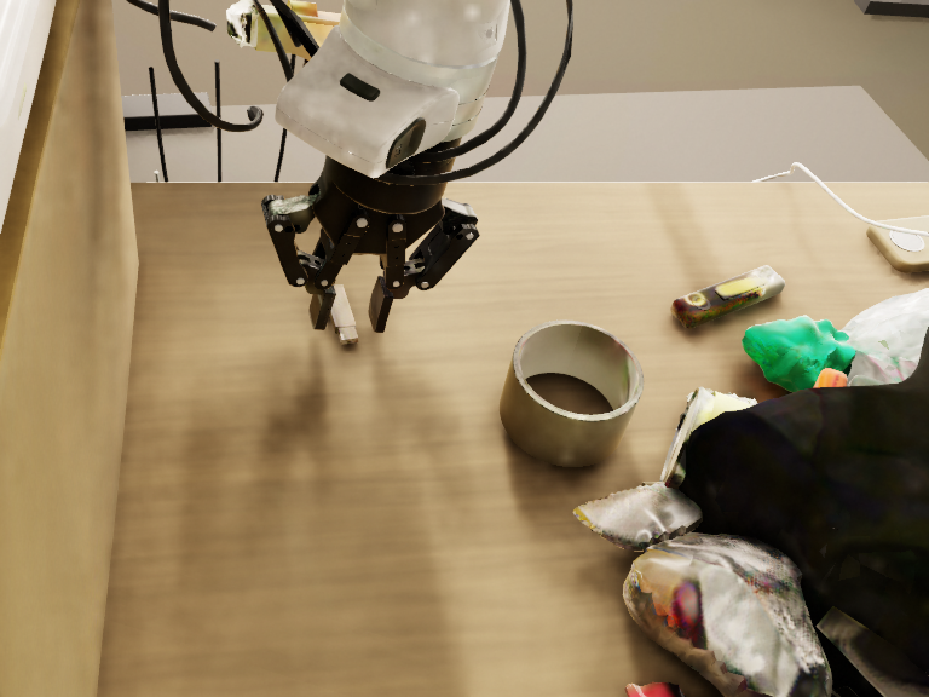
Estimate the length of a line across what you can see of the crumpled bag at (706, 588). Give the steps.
True size ≈ 16.2 cm
Opposite edges: (591, 500), (832, 684)
Apparent size = sqrt((832 - 591)^2 + (684 - 500)^2) = 303 px
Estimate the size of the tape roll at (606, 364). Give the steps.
True size ≈ 9.7 cm
Opposite edges: (548, 462), (593, 325)
Apparent size = sqrt((593 - 548)^2 + (462 - 325)^2) = 144 px
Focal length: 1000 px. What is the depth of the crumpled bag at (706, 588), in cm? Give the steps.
Distance from the camera = focal length * true size / apparent size = 1000 * 16.2 / 303 = 53.5 cm
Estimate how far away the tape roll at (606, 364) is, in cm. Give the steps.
Distance from the camera = focal length * true size / apparent size = 1000 * 9.7 / 144 = 67.4 cm
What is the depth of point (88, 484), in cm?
48.1
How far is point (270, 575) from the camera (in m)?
0.561
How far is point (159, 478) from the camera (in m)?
0.592
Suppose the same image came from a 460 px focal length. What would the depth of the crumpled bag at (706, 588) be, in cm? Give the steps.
Distance from the camera = focal length * true size / apparent size = 460 * 16.2 / 303 = 24.6 cm
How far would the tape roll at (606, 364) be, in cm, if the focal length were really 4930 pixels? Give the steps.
Distance from the camera = focal length * true size / apparent size = 4930 * 9.7 / 144 = 332.1 cm
